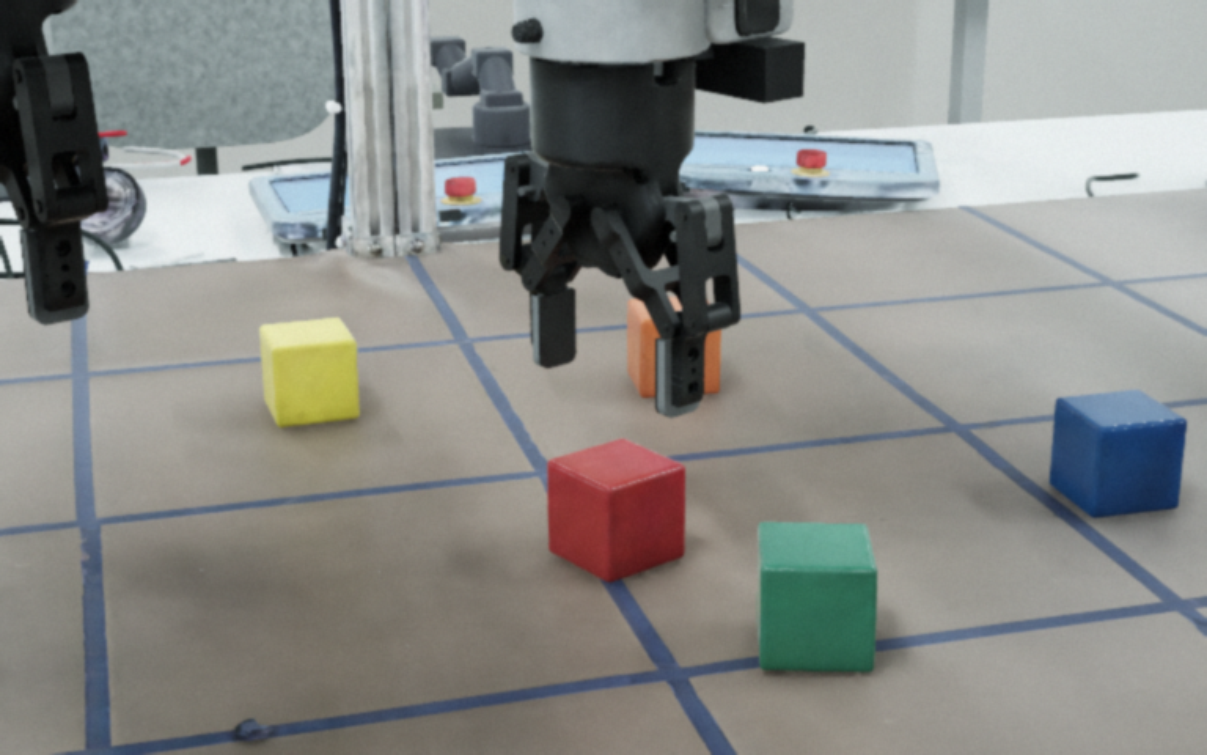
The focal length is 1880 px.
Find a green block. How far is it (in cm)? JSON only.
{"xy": [813, 581], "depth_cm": 79.5}
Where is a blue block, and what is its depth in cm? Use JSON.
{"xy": [1135, 466], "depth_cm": 95.9}
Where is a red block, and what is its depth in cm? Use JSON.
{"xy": [638, 497], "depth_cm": 89.0}
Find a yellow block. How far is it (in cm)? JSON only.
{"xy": [327, 371], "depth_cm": 109.0}
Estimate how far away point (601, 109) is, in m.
0.820
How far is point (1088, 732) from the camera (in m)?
0.763
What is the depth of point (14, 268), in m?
1.716
